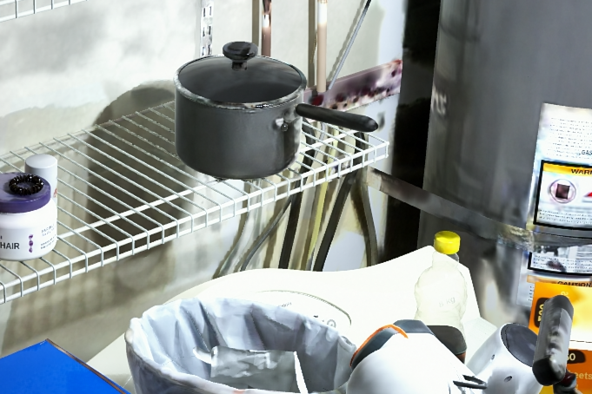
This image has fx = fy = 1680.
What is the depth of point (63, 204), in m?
2.538
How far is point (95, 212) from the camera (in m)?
2.591
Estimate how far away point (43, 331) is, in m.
2.607
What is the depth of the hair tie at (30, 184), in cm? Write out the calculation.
Physical size ≈ 4.3 cm
Edge pixels: (8, 184), (43, 184)
Size in pixels = 43 − 8 = 35 px
Distance = focal length × physical size / size in pixels = 1680 × 4.3 / 35 = 206.4 cm
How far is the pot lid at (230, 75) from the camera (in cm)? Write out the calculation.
Physical size ≈ 18.6 cm
Edge pixels: (174, 75), (304, 75)
Size in pixels = 304 − 174 = 130 px
Distance = focal length × physical size / size in pixels = 1680 × 18.6 / 130 = 240.4 cm
